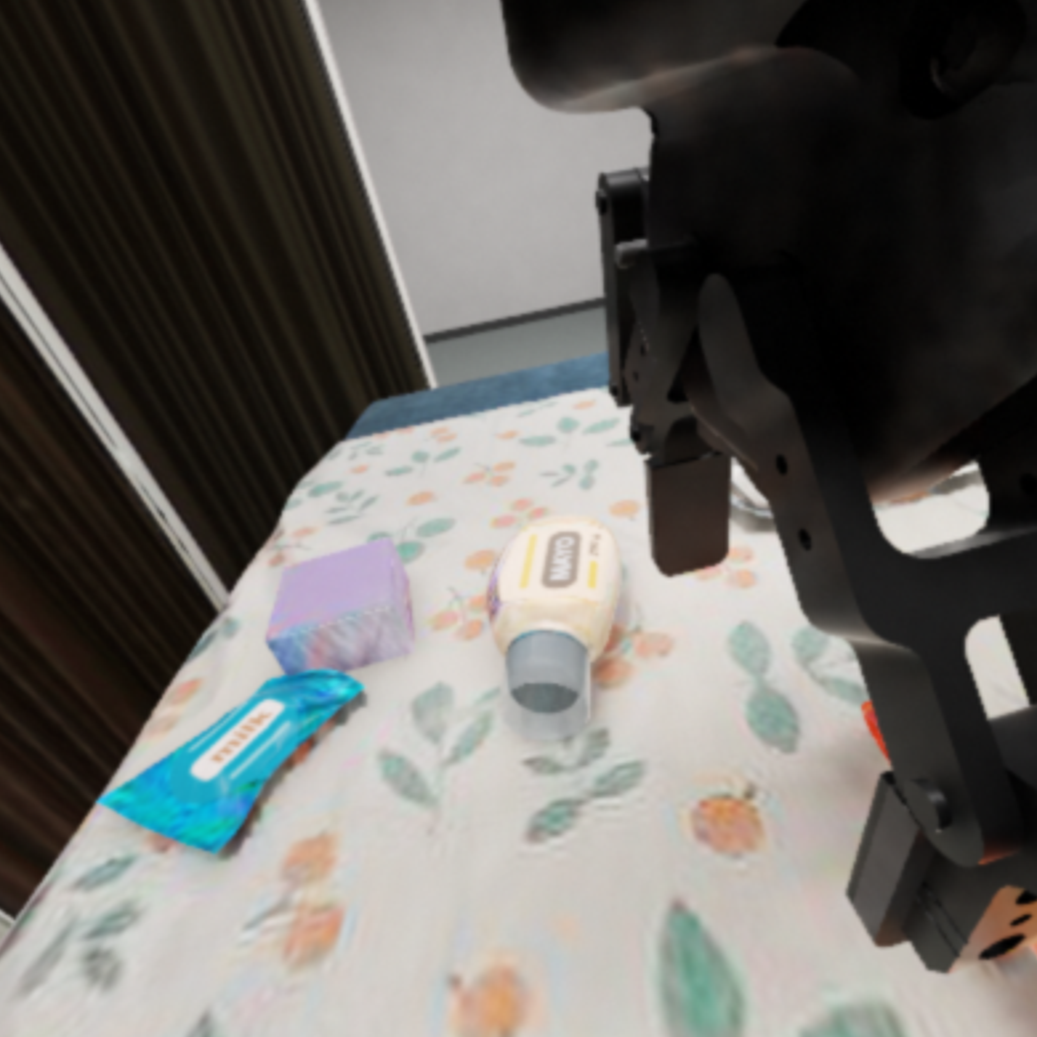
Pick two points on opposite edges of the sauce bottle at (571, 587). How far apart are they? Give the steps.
True span ≈ 7.5 cm
Opposite edges: (489, 582), (619, 590)
Span in pixels = sqrt((619 - 489)^2 + (590 - 582)^2) = 130 px
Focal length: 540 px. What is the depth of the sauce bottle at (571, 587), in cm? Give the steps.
Distance from the camera = focal length * true span / span in pixels = 540 * 7.5 / 130 = 31.2 cm
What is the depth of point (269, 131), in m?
0.802
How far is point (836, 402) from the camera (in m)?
0.058
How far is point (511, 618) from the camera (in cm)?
28.4
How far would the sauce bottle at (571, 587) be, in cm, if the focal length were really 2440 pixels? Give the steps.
Distance from the camera = focal length * true span / span in pixels = 2440 * 7.5 / 130 = 140.8 cm
